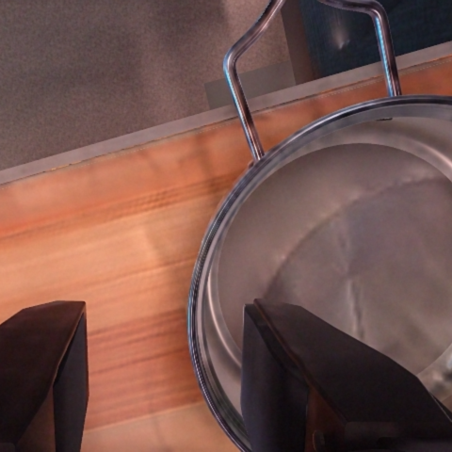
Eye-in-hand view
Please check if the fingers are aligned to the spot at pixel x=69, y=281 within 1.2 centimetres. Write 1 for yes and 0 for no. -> 0
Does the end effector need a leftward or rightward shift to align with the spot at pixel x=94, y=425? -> Left
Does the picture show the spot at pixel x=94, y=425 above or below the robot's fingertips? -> Below
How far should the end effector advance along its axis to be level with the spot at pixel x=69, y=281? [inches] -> About 1.8 inches
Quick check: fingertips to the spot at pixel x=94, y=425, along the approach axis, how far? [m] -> About 0.044 metres
